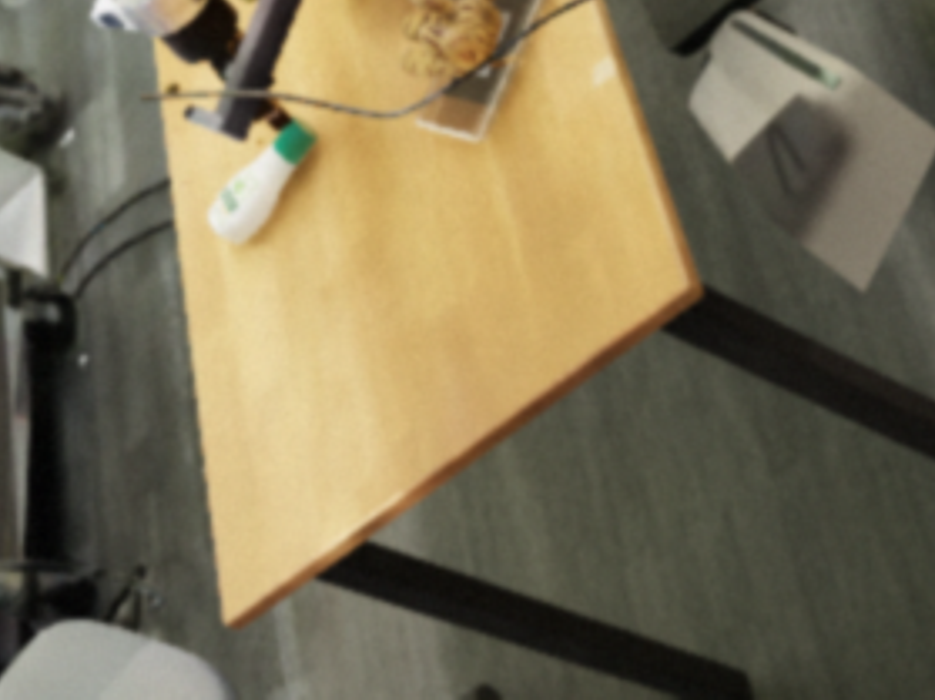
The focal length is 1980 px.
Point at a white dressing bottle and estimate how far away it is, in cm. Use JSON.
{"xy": [239, 226], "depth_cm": 207.2}
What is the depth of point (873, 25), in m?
2.52
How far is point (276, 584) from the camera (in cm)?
186.0
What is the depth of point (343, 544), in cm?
181.1
